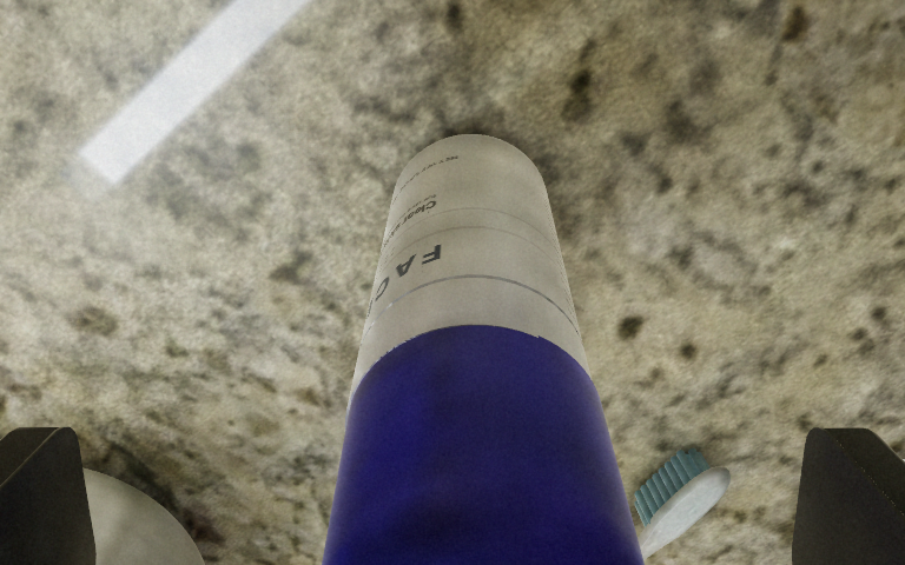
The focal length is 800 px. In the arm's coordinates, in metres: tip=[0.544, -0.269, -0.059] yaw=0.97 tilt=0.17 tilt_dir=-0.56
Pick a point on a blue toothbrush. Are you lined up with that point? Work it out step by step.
Blue toothbrush: at (682, 478)
Going straight down, the gripper lands at: (444, 431)
Error right in the image: about 0.063 m
Error up in the image: about -0.074 m
Image right, in the arm's axes = (cos(yaw), sin(yaw)) = (cos(0.97), sin(0.97)) = (0.565, 0.825)
Image up, in the arm's axes = (-sin(yaw), cos(yaw)) = (-0.825, 0.565)
Move = error right * image right + error up * image up = 0.063 * (0.565, 0.825) + (-0.074) * (-0.825, 0.565) = (0.097, 0.010) m
New position = tip + move = (0.544, -0.269) + (0.097, 0.010) = (0.641, -0.259) m
Length of the move = sqrt(0.097^2 + 0.010^2) = 0.098 m
Lined up (within 0.02 m)? 0.098 >= 0.02, so no
